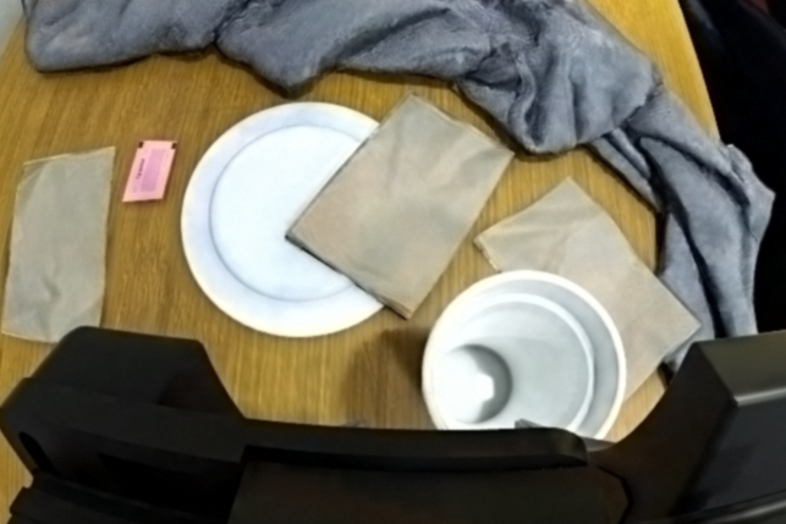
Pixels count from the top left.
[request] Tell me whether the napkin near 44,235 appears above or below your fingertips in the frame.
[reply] above
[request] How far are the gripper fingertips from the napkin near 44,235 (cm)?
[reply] about 37.2cm
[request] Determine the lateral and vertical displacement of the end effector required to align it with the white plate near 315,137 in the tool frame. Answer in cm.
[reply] left by 9.6cm, up by 1.4cm
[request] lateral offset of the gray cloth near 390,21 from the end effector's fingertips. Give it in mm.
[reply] left by 41mm
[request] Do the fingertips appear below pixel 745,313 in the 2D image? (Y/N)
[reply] Y
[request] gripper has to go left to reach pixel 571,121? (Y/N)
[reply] N
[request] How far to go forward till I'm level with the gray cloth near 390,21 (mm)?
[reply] about 309mm
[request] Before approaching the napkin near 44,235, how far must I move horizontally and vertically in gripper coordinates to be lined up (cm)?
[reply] left by 32.2cm, down by 3.6cm
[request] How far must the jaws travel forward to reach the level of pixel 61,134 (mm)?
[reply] about 250mm
